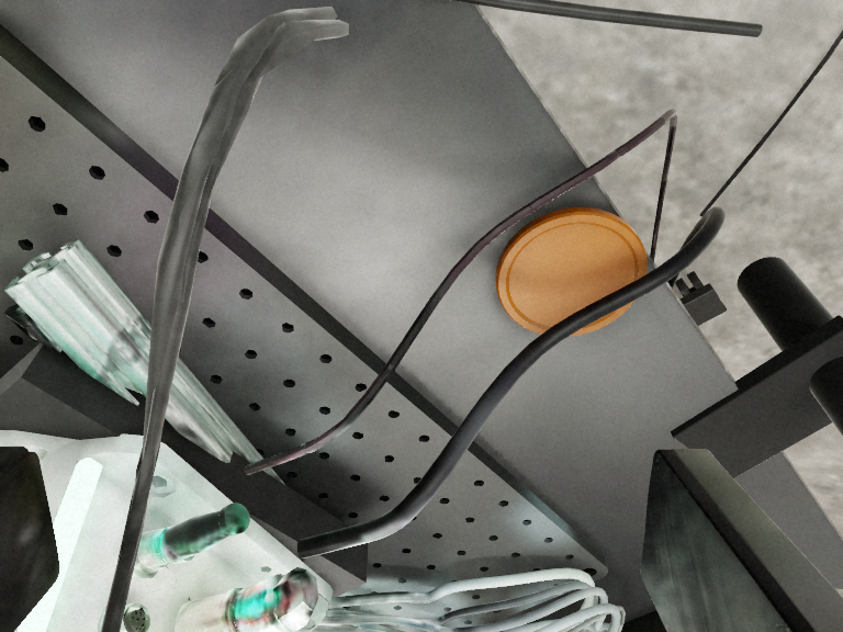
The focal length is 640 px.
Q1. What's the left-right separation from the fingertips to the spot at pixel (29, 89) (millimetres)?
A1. left by 131 millimetres

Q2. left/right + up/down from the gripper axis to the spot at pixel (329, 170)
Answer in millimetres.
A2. left by 28 millimetres and up by 35 millimetres

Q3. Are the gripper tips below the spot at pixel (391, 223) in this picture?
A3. yes

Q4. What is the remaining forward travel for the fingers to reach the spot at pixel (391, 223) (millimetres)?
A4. 189 millimetres

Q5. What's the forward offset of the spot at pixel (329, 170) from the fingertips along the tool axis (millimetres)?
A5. 180 millimetres

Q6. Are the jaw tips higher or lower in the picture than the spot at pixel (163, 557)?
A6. higher

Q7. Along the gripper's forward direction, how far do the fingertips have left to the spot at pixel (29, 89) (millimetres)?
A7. 150 millimetres

